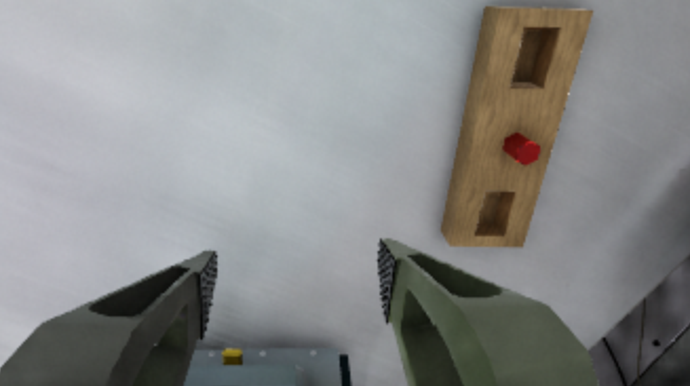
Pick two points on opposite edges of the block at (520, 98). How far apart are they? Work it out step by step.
True span ≈ 18.8 cm
Opposite edges: (491, 246), (539, 6)
Span in the image = √((539 - 491)² + (246 - 6)²) = 245 px
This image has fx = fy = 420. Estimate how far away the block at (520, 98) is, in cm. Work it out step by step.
Distance = focal length × true span / span in the image = 420 × 18.8 / 245 = 32.2 cm
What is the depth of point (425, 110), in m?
0.339
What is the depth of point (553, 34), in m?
0.294
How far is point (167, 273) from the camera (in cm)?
12.4
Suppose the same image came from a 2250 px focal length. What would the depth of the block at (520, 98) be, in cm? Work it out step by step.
Distance = focal length × true span / span in the image = 2250 × 18.8 / 245 = 172.7 cm
